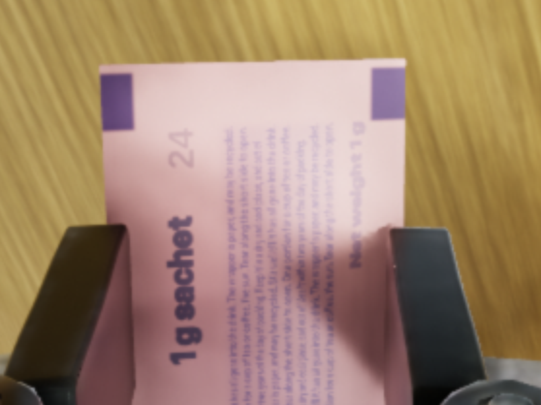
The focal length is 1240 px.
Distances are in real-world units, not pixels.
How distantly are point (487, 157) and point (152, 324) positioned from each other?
16.4cm

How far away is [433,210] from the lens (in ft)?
1.003

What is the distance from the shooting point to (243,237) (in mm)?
144

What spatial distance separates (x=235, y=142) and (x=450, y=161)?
0.535 feet

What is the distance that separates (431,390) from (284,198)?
0.039m

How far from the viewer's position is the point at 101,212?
0.321 meters

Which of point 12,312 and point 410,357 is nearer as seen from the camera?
point 410,357

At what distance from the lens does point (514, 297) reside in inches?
12.42

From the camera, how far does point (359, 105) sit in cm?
14.1

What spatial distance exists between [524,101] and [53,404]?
0.196 meters

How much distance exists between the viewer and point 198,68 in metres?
0.140

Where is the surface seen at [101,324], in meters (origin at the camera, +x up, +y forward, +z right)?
(-0.012, 0.125, -0.017)

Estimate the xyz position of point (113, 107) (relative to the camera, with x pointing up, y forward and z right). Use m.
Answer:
(0.011, 0.141, -0.018)

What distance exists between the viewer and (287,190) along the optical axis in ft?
0.468

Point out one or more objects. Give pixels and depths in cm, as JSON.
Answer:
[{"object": "pink packet", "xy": [216, 262], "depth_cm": 14.5}]

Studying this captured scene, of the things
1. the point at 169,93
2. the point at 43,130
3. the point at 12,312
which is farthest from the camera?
the point at 12,312

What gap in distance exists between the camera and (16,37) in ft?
0.979

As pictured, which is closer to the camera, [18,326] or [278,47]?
[278,47]
